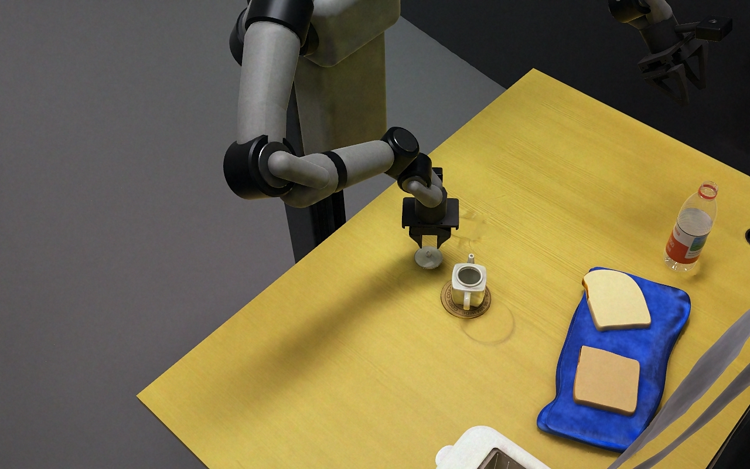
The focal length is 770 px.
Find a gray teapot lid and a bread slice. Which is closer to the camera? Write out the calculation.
Gray teapot lid: pixel (425, 259), depth ≈ 148.1 cm
Bread slice: pixel (618, 374), depth ≈ 128.4 cm
Comparison: 128.4 < 148.1
Answer: bread slice
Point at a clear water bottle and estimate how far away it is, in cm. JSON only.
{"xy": [685, 231], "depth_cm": 137.0}
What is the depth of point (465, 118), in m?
2.817
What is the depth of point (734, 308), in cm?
141.1
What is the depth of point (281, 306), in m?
1.441
